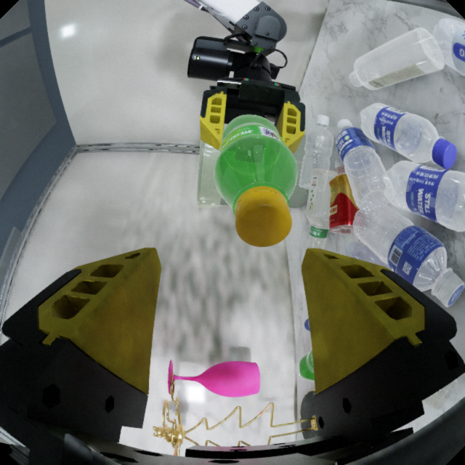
- How far are you from the green plastic bottle at column 242, row 157? Measure from the fingertips. Answer in cm. Format: JSON
- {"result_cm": 6.3}
- Does the TCP fall short of the translucent plastic bottle at column 398, row 55 after 8 cm along its heading? Format: JSON
- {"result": true}
- Lateral offset direction of the translucent plastic bottle at column 398, row 55 relative to the TCP: left or right? Format: JSON
- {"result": "right"}
